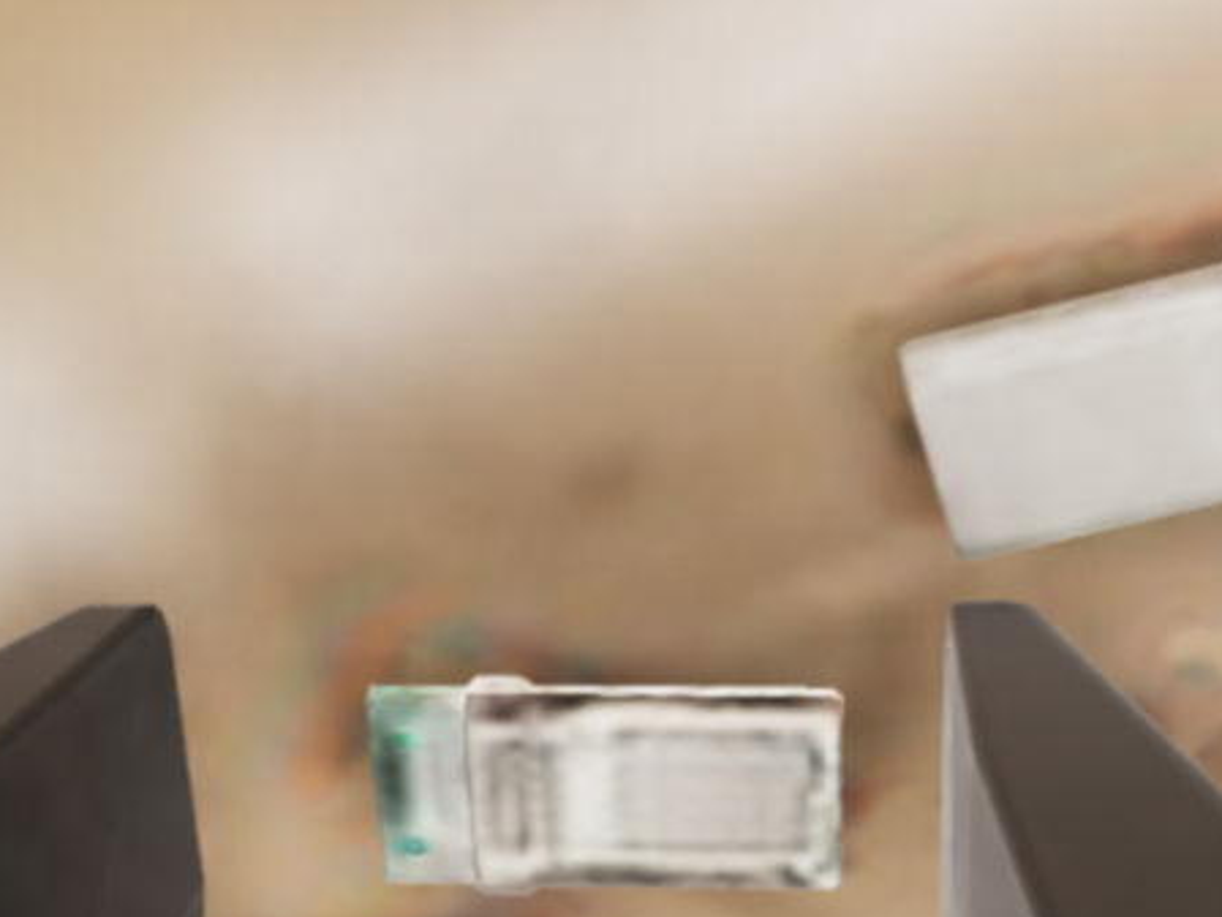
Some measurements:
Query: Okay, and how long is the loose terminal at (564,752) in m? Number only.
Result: 0.017
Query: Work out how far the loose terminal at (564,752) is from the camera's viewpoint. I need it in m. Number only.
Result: 0.090
